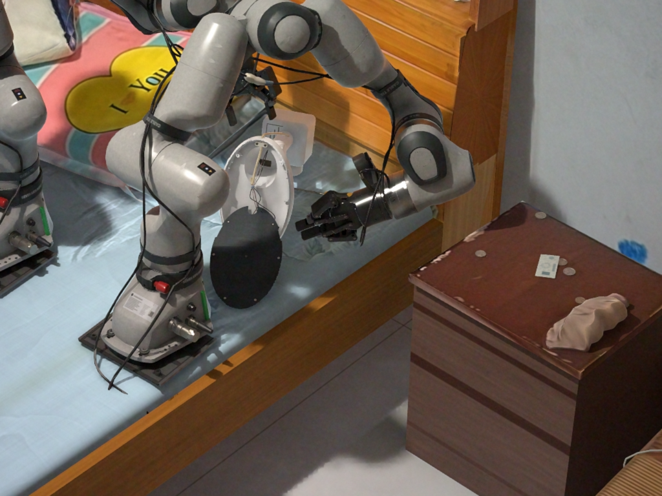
(1) In this image, is the crumpled cloth at (x=590, y=320) over 5 metres away from the camera?
Solution: No.
(2) Between pixel (x=114, y=163) and pixel (x=85, y=19), which is nearer the lens?
Solution: Pixel (x=114, y=163).
(3) Give me the difference in range between pixel (x=72, y=6) and the paper money note at (x=551, y=261), the first being farther.
Solution: 0.57 metres.
